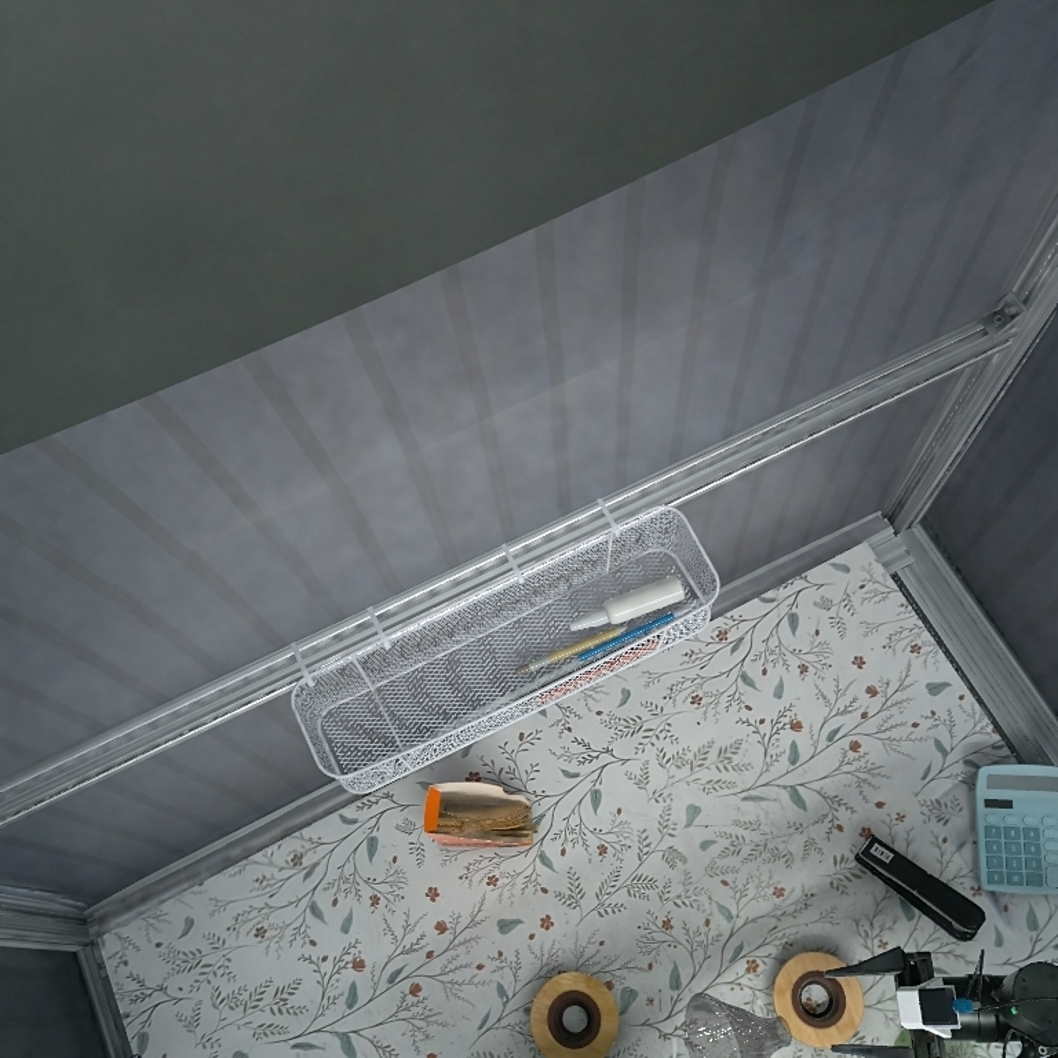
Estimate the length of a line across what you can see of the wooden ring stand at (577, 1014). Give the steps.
True size ~ 10.0 cm
Endpoints: (530, 1014), (618, 1014)
Apparent size = 618 - 530 = 88 px
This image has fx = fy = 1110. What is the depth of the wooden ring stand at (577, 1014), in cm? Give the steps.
Depth = focal length * true size / apparent size = 1110 * 10.0 / 88 = 126.1 cm
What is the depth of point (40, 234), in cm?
188.9
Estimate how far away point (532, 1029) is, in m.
1.259
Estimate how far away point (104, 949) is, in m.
1.355
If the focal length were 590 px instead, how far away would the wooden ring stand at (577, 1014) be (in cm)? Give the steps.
Depth = focal length * true size / apparent size = 590 * 10.0 / 88 = 67.0 cm
